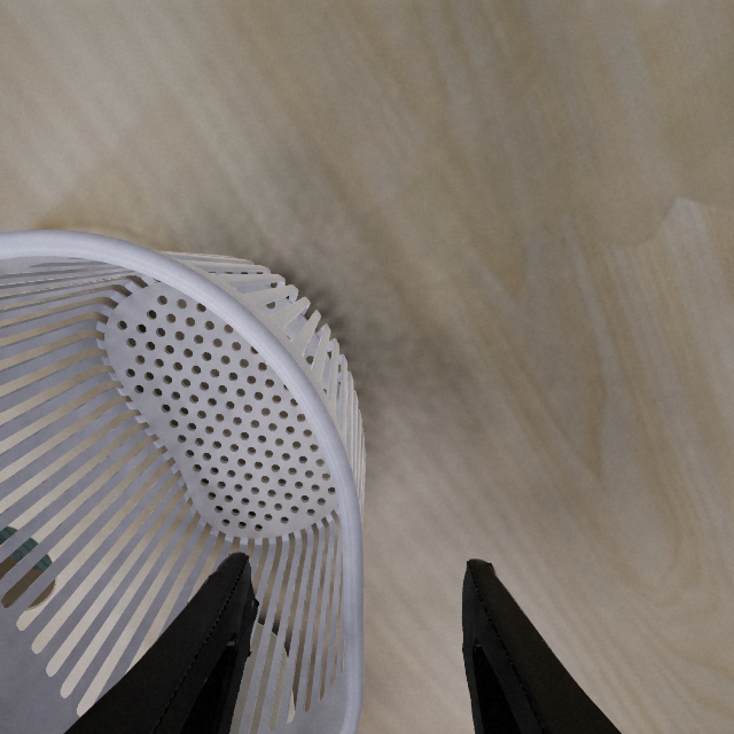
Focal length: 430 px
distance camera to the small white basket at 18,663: 4 inches.
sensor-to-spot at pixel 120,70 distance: 5 inches.
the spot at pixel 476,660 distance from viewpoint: 3 inches.
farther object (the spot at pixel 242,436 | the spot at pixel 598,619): The spot at pixel 598,619.
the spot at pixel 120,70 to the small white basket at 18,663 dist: 7 inches.
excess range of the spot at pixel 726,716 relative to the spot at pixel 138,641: 3 inches.
